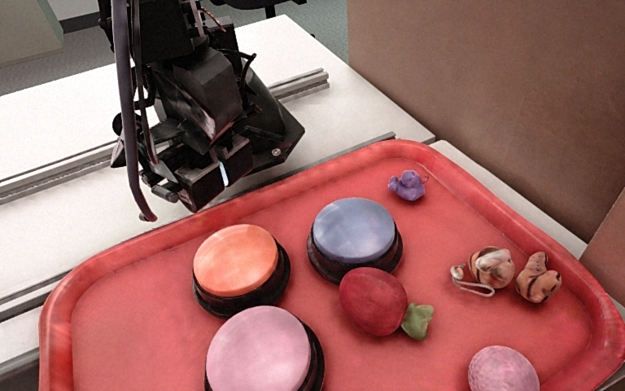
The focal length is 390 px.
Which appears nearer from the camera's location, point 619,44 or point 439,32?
point 619,44

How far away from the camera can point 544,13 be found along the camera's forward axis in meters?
0.326

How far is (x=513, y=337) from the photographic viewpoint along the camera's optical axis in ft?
0.958

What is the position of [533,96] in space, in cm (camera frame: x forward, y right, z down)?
(36.4, 20.9, -9.4)

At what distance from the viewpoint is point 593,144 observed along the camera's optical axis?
0.328 m

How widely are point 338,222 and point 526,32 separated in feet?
0.789

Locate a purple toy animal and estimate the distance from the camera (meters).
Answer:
(403, 187), 0.395 meters

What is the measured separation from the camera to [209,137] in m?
0.231

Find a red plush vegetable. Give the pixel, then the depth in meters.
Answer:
(386, 299), 0.277 meters

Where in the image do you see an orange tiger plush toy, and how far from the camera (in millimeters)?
(494, 274), 300 millimeters

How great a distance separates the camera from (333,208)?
0.354 metres

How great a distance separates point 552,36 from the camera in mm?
326

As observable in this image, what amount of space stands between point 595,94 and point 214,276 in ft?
1.122

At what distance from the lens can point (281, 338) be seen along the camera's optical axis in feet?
0.873

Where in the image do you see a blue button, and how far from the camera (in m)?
(369, 226), 0.330 m

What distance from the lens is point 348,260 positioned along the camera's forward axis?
320 mm

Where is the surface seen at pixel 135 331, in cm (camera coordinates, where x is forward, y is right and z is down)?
(32.6, -15.0, 11.5)

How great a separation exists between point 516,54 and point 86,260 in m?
0.453

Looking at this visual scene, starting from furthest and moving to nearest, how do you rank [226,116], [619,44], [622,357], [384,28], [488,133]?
[384,28] → [488,133] → [619,44] → [622,357] → [226,116]

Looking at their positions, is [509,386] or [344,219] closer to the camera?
[509,386]

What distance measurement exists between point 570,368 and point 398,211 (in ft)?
0.619

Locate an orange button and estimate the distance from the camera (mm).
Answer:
(246, 254), 321 mm
